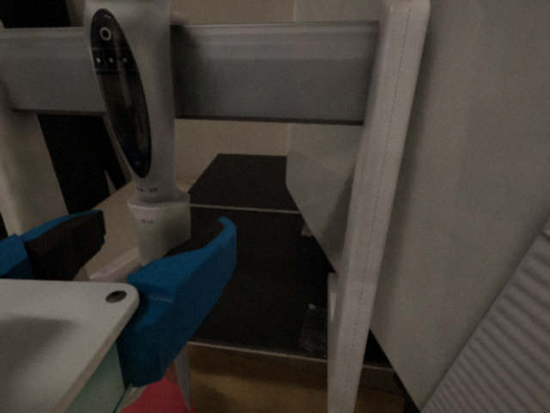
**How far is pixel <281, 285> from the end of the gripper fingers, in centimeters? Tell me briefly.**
It measures 19.0 centimeters.

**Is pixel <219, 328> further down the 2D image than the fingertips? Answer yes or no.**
Yes.

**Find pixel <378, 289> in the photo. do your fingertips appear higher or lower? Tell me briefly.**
In the photo, the fingertips appear higher than pixel <378, 289>.

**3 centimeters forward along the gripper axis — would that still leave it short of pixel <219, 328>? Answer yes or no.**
Yes.

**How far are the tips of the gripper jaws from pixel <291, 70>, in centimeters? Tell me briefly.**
It's 13.7 centimeters.

